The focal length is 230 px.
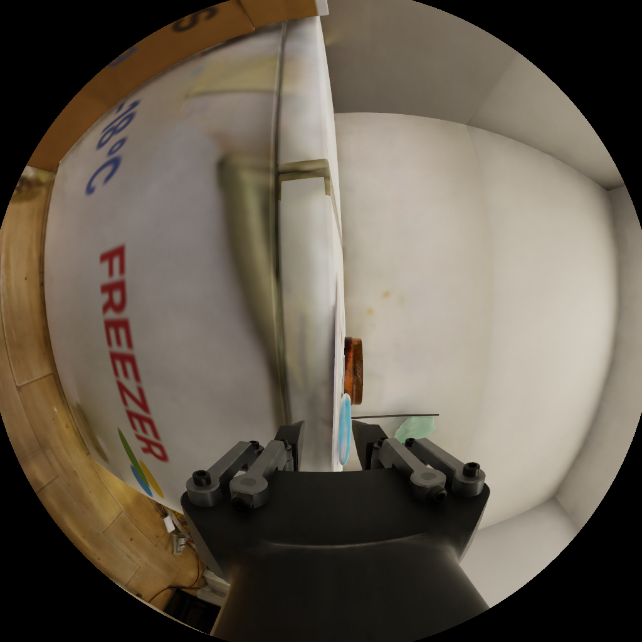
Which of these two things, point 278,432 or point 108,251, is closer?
point 278,432

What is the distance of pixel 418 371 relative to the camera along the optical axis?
789mm

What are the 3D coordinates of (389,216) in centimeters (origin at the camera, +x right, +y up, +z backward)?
(23.7, 36.4, -72.2)

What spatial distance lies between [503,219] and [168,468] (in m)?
1.267

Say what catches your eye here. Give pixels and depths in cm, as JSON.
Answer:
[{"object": "white square board", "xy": [336, 355], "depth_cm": 19.0}, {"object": "blue handled knife", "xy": [347, 419], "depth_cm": 21.9}, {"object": "freezer lid", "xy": [307, 136], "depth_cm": 18.2}]

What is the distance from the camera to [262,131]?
18.3 cm

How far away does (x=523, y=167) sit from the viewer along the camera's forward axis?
588 millimetres

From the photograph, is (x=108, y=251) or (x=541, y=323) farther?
(x=541, y=323)

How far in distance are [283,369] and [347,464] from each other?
893mm

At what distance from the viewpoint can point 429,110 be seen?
572mm

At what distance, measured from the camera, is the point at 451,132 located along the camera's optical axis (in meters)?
0.622

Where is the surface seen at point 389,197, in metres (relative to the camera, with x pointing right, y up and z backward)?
(0.243, 0.437, -0.710)

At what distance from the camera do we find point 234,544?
31 mm

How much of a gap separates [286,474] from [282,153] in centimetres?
25.6

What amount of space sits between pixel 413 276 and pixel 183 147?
0.742m

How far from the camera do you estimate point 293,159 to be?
0.189 meters

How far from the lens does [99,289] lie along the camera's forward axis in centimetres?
24.3
